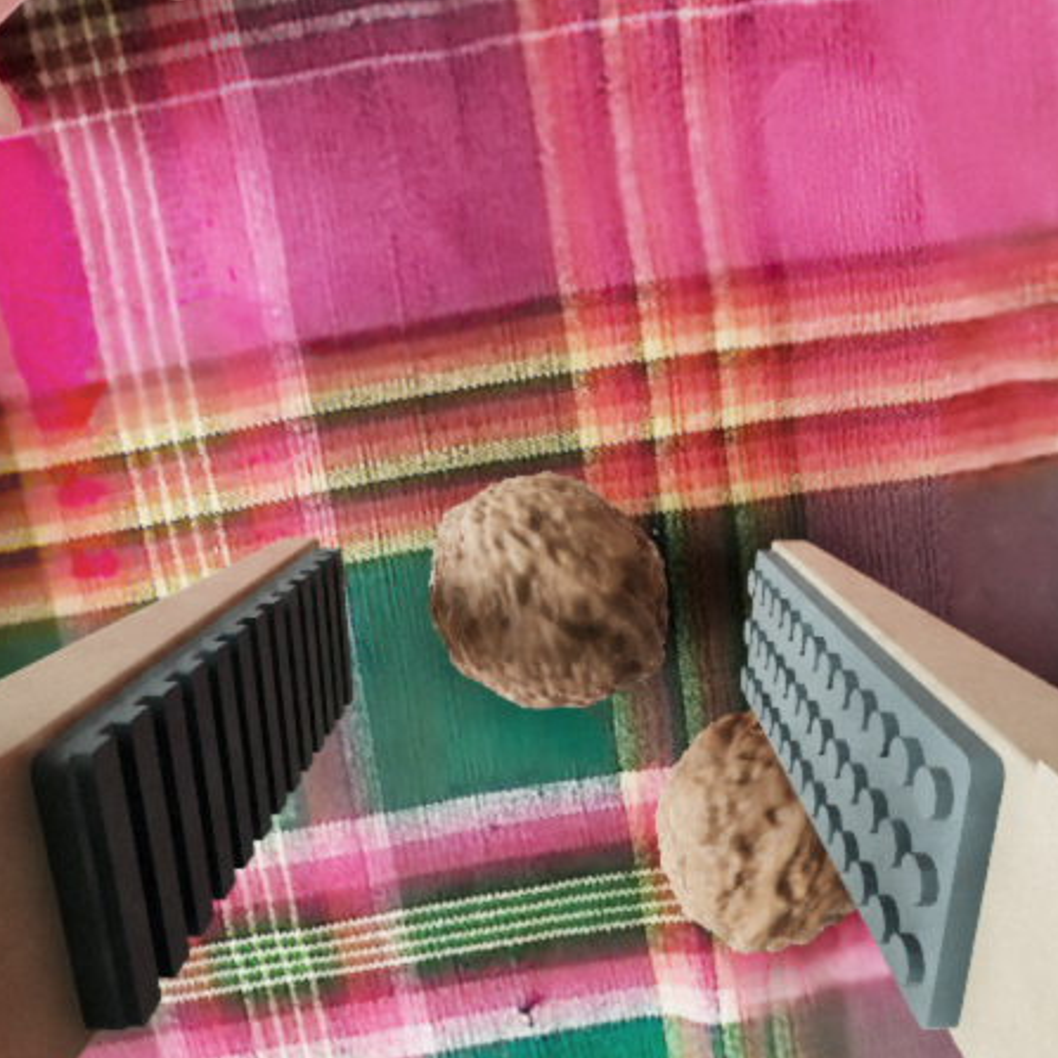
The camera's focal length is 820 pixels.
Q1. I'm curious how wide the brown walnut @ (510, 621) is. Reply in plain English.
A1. The width across the brown walnut @ (510, 621) works out to 1.1 in.

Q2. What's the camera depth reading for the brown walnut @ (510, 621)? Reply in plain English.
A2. From the lens, the brown walnut @ (510, 621) is about 3.7 in away.

